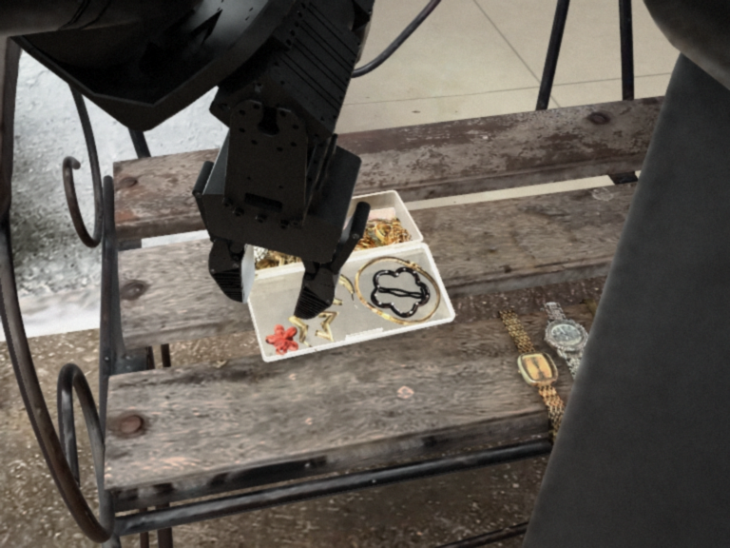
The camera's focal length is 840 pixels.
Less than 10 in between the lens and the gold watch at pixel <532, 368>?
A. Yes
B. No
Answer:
B
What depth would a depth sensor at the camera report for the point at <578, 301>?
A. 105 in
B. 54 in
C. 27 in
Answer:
B
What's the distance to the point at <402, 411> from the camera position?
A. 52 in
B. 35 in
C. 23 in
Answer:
C
